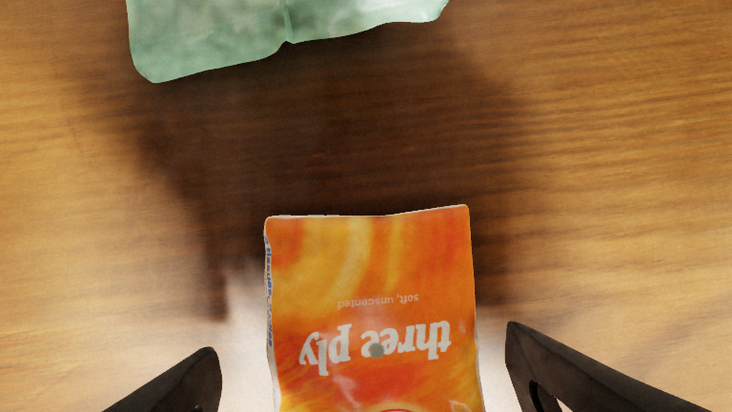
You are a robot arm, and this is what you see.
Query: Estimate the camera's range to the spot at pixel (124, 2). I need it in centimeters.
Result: 10.2 cm.
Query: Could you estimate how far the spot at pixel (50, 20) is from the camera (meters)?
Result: 0.102 m.
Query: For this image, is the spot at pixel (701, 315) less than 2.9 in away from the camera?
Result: No.
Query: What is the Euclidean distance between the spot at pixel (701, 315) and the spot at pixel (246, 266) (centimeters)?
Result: 15.9 cm.
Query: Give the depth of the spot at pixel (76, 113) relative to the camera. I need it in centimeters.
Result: 10.4 cm.
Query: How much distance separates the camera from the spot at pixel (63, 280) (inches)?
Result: 4.2 in.
